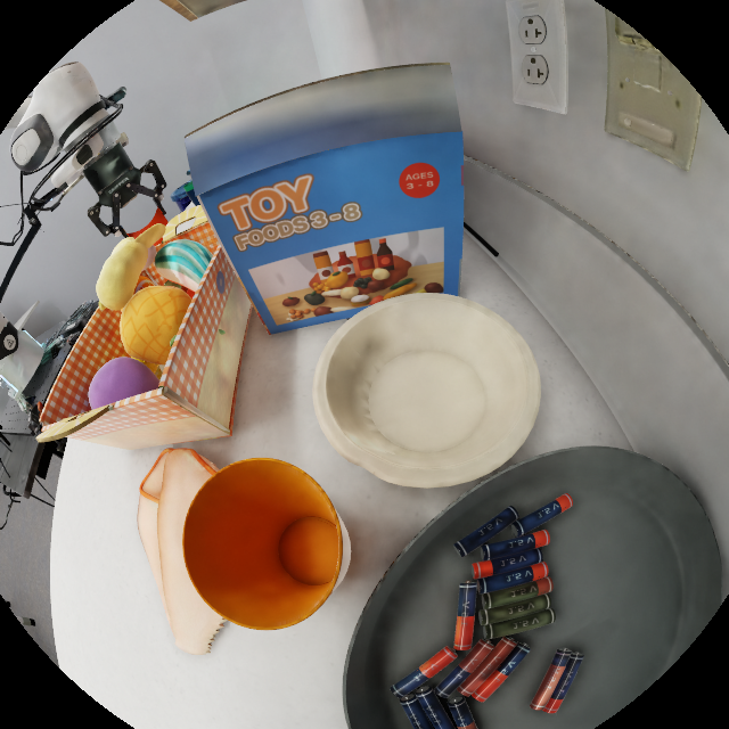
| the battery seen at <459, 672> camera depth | 3.7 in |
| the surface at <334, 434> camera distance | 6.9 in |
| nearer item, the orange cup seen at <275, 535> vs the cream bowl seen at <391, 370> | the orange cup |
